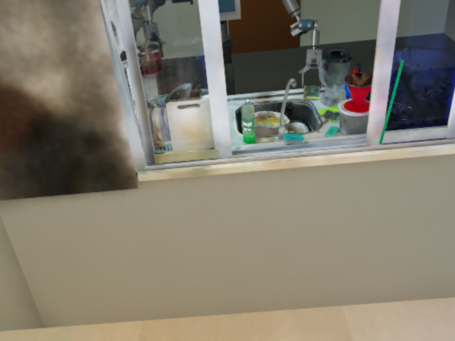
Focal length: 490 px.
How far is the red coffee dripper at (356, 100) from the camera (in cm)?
233.2
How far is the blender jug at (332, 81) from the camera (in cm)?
249.0
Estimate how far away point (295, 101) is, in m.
2.684
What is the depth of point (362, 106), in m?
2.253
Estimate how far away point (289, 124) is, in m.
2.669
